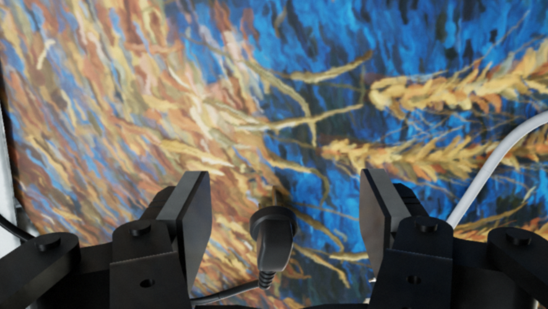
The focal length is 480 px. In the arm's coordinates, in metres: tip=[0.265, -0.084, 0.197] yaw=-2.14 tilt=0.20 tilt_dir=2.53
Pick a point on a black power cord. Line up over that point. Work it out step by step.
Black power cord: pixel (23, 237)
Spot straight below the gripper: (288, 50)
Error right in the picture ~ -0.191 m
Error up in the picture ~ -0.133 m
Picture right, in the arm's axes = (cos(yaw), sin(yaw)) = (cos(-2.14), sin(-2.14)) = (-0.539, -0.842)
Picture up, in the arm's axes = (-sin(yaw), cos(yaw)) = (0.842, -0.539)
Move = error right * picture right + error up * picture up = -0.191 * (-0.539, -0.842) + (-0.133) * (0.842, -0.539) = (-0.009, 0.233) m
Target = tip + move = (0.265, -0.084) + (-0.009, 0.233) = (0.256, 0.149) m
Distance to move = sqrt((-0.009)**2 + 0.233**2) = 0.233 m
Lined up before the move (within 0.02 m)? 0.233 >= 0.02, so no
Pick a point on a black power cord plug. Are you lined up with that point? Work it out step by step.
Black power cord plug: pixel (282, 230)
Spot straight below the gripper: (288, 50)
Error right in the picture ~ -0.005 m
Error up in the picture ~ -0.105 m
Picture right, in the arm's axes = (cos(yaw), sin(yaw)) = (cos(-2.14), sin(-2.14)) = (-0.539, -0.842)
Picture up, in the arm's axes = (-sin(yaw), cos(yaw)) = (0.842, -0.539)
Move = error right * picture right + error up * picture up = -0.005 * (-0.539, -0.842) + (-0.105) * (0.842, -0.539) = (-0.086, 0.061) m
Target = tip + move = (0.265, -0.084) + (-0.086, 0.061) = (0.179, -0.023) m
Distance to move = sqrt((-0.086)**2 + 0.061**2) = 0.105 m
Lined up (within 0.02 m)? 0.105 >= 0.02, so no
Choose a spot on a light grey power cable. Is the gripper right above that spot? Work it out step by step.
Light grey power cable: pixel (511, 136)
Spot straight below the gripper: (288, 50)
Error right in the picture ~ 0.143 m
Error up in the picture ~ -0.057 m
Picture right, in the arm's axes = (cos(yaw), sin(yaw)) = (cos(-2.14), sin(-2.14)) = (-0.539, -0.842)
Picture up, in the arm's axes = (-sin(yaw), cos(yaw)) = (0.842, -0.539)
Move = error right * picture right + error up * picture up = 0.143 * (-0.539, -0.842) + (-0.057) * (0.842, -0.539) = (-0.125, -0.090) m
Target = tip + move = (0.265, -0.084) + (-0.125, -0.090) = (0.140, -0.174) m
Distance to move = sqrt((-0.125)**2 + (-0.090)**2) = 0.154 m
Lined up (within 0.02 m)? 0.154 >= 0.02, so no
